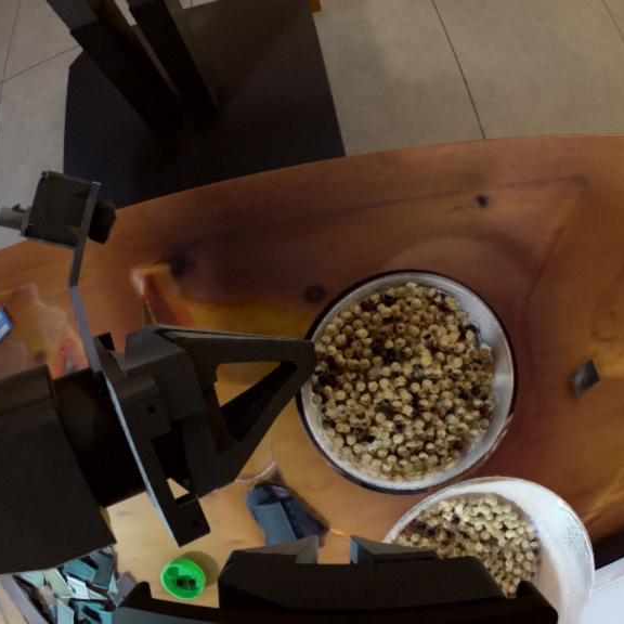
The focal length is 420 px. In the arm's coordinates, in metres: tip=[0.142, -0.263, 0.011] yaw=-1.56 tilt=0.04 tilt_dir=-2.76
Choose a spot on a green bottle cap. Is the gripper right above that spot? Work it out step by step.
Green bottle cap: at (186, 572)
Going straight down, the gripper lands at: (331, 486)
Gap right in the image ≈ -0.101 m
Gap up in the image ≈ -0.071 m
Image right, in the arm's axes = (cos(yaw), sin(yaw)) = (cos(-1.56), sin(-1.56)) = (0.011, -1.000)
Image up, in the arm's axes = (-sin(yaw), cos(yaw)) = (1.000, 0.011)
Move = gap right × image right + gap up × image up = -0.101 × (0.011, -1.000) + (-0.071) × (1.000, 0.011) = (-0.072, 0.100) m
Target = tip + move = (0.142, -0.263) + (-0.072, 0.100) = (0.070, -0.163) m
Length of the move = √((-0.072)² + 0.100²) = 0.123 m
Lined up (within 0.02 m)? 0.123 ≥ 0.02, so no
